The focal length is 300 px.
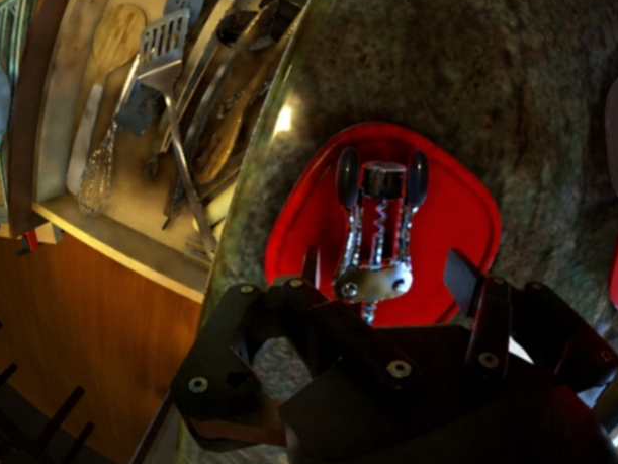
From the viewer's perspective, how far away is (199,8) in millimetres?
290

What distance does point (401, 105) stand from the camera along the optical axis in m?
0.183

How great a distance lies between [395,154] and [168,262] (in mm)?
334

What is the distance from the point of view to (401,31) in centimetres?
16.5

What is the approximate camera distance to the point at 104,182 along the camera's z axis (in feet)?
1.294

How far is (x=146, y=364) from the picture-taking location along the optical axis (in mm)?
1609

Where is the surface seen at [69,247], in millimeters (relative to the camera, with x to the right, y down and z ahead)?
(-1384, 94, 1365)

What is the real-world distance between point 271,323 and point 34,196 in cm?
48.9

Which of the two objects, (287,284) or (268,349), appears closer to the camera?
(287,284)

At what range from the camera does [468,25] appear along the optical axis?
156mm

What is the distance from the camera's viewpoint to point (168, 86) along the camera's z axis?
0.306 m

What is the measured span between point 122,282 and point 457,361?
1694mm

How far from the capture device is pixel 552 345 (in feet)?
0.284

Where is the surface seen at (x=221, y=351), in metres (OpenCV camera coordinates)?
(-0.025, 0.033, 0.078)

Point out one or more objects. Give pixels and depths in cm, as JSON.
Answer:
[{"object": "metal slotted spatula", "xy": [150, 74], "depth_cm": 29.2}, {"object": "slotted utensil", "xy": [201, 44], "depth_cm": 29.0}, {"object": "wooden paddle", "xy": [118, 20], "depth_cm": 29.9}, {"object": "metal whisk", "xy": [108, 135], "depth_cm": 35.4}, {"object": "flat kitchen utensil", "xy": [137, 127], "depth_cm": 31.8}]

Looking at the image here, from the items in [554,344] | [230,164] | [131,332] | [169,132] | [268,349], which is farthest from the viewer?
[131,332]

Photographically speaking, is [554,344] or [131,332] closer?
[554,344]

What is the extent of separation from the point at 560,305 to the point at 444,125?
0.140 meters
